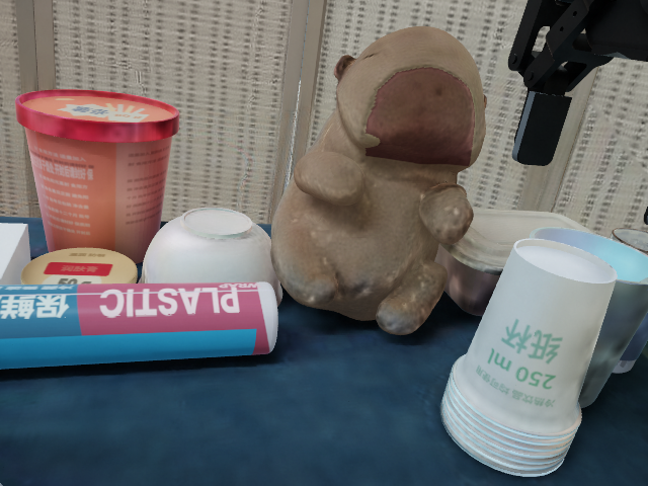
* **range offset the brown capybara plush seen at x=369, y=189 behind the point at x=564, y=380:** 82 millimeters
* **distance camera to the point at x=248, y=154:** 1070 millimeters
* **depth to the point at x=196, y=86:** 1009 millimeters
